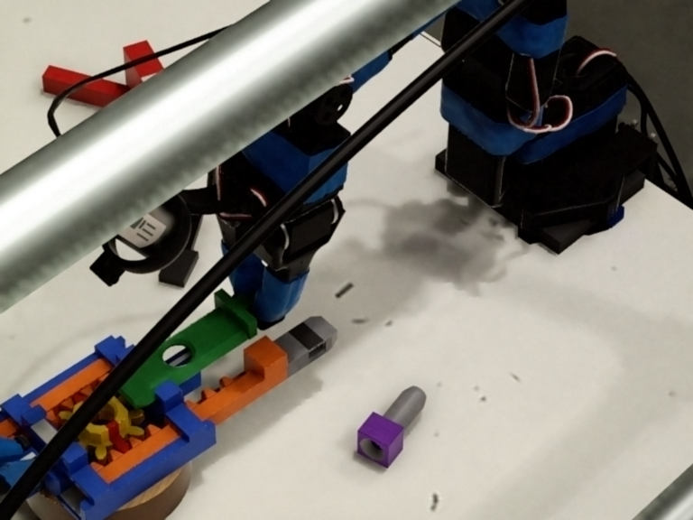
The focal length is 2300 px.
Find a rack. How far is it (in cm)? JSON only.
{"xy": [263, 357], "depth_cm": 123.1}
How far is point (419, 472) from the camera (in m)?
1.245
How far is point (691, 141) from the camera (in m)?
2.465
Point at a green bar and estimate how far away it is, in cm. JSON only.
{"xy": [216, 336], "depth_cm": 123.1}
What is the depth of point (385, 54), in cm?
114.2
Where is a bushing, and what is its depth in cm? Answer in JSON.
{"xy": [394, 422], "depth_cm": 124.6}
